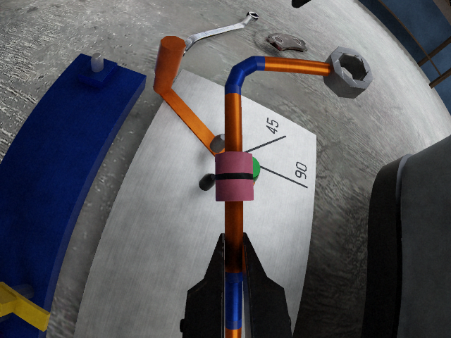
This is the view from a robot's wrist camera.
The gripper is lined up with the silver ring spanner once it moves 51 mm to the left and 89 mm up.
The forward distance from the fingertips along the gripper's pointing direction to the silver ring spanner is 266 mm.
